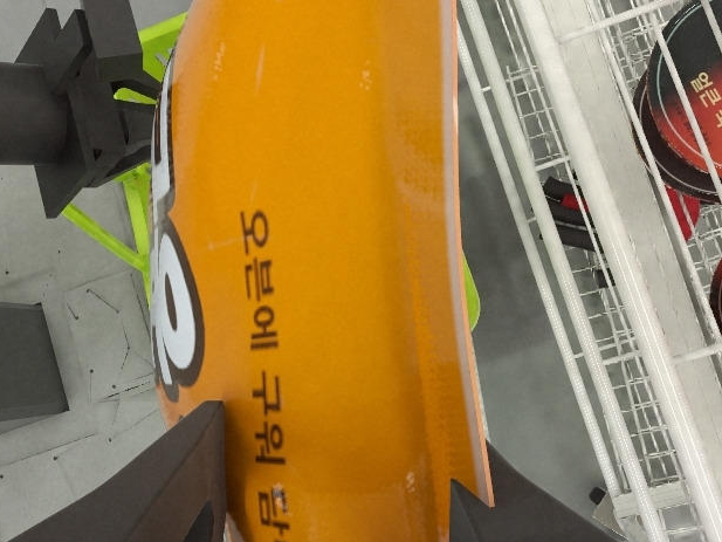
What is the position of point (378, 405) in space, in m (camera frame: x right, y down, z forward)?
(0.002, 0.016, 0.093)

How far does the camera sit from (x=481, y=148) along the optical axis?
3.380 ft

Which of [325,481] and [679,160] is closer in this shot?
[325,481]

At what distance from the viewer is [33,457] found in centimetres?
84.5

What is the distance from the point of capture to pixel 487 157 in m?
1.027

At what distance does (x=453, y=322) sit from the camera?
0.076 metres

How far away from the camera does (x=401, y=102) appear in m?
0.086

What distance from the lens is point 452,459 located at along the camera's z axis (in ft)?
0.264

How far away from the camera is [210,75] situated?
0.112 metres

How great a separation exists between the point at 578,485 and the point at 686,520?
0.417ft

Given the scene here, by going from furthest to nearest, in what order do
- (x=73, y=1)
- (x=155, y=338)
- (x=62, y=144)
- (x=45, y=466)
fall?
(x=73, y=1)
(x=45, y=466)
(x=62, y=144)
(x=155, y=338)

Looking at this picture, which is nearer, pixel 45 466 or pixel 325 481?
pixel 325 481

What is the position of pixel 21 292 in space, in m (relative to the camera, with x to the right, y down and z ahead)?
(-0.372, 0.023, 0.870)

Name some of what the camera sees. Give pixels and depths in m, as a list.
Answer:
- snack rack (537, 18): 0.378 m

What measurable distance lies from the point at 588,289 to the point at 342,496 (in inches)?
36.79

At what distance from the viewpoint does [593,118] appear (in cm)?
62.9

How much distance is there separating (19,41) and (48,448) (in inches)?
25.51

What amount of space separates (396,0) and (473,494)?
5.2cm
